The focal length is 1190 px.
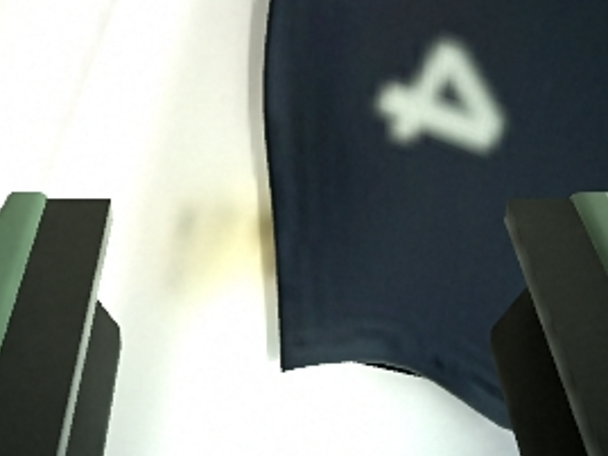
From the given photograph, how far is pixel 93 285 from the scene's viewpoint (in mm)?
123

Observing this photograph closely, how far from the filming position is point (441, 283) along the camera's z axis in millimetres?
266

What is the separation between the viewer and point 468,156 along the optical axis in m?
0.250

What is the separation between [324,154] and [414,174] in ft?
0.066

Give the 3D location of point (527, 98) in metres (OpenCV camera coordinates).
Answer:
(0.046, -0.027, 0.246)

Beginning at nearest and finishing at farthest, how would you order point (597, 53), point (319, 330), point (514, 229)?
point (514, 229) < point (597, 53) < point (319, 330)

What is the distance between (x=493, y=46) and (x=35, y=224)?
0.429ft

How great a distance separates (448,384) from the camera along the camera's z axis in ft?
0.925

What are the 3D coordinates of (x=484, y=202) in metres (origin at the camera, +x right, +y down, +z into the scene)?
(0.039, -0.006, 0.257)

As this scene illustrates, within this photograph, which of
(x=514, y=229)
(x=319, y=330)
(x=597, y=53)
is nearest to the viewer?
(x=514, y=229)

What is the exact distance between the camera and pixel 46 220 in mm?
133

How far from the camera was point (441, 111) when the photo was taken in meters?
0.243

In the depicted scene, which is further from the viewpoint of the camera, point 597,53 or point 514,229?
point 597,53

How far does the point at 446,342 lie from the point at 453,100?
2.41 inches

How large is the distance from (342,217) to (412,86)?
0.106 feet

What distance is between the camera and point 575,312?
12.0 centimetres

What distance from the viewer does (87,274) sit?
124mm

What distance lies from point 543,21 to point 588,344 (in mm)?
135

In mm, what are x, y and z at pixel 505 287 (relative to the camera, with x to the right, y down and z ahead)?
(45, 13, 271)

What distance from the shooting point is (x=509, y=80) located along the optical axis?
243mm

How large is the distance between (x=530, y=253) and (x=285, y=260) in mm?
131

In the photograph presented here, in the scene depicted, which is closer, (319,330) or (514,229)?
(514,229)
